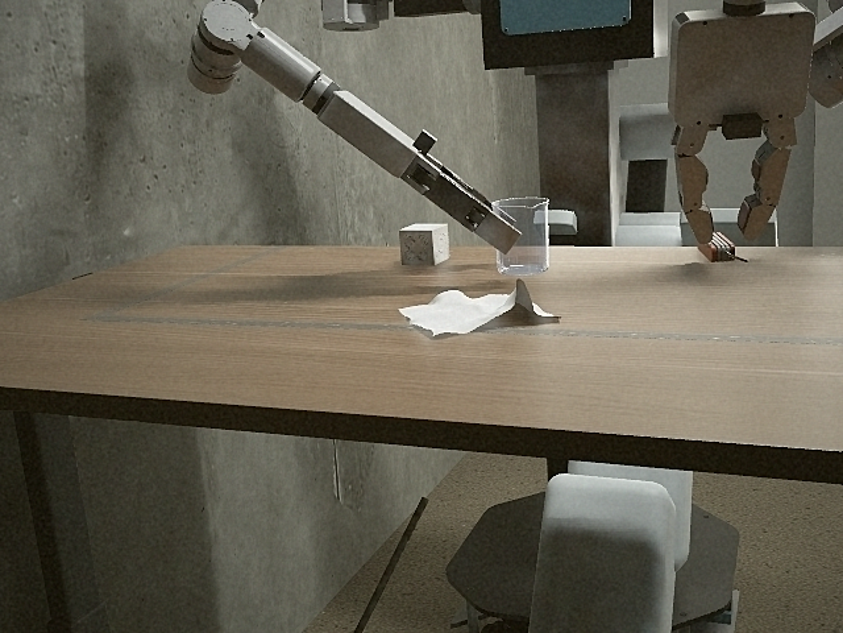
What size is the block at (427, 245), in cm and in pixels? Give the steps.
True span ~ 7.2 cm
Endpoints: (400, 245), (449, 245)
Apparent span = 449 - 400 = 49 px
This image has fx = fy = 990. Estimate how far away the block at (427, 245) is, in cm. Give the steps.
Distance = focal length * true span / apparent span = 990 * 7.2 / 49 = 145.5 cm
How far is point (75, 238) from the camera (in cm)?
153.9
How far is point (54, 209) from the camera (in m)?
1.497
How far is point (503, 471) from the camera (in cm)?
299.1
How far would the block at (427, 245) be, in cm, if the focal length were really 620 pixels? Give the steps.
Distance = focal length * true span / apparent span = 620 * 7.2 / 49 = 91.1 cm
